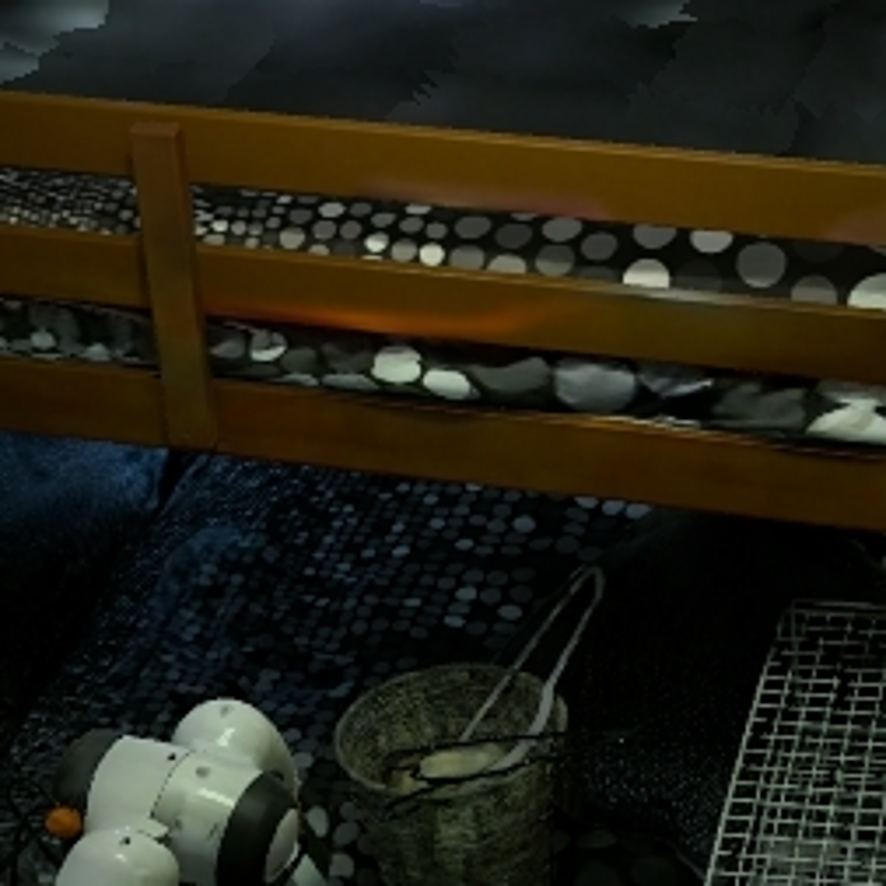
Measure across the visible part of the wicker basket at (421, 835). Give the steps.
Real span ≈ 22.9 cm
Edge pixels: (364, 828), (556, 793)
Span in the image = √((556 - 364)² + (828 - 793)²) = 195 px
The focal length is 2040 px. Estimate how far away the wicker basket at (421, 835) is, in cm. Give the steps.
Distance from the camera = focal length × real span / span in the image = 2040 × 22.9 / 195 = 239.6 cm
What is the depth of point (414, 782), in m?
2.429
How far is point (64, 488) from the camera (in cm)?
322.2
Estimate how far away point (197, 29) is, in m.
2.617
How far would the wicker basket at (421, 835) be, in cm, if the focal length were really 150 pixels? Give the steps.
Distance from the camera = focal length × real span / span in the image = 150 × 22.9 / 195 = 17.6 cm
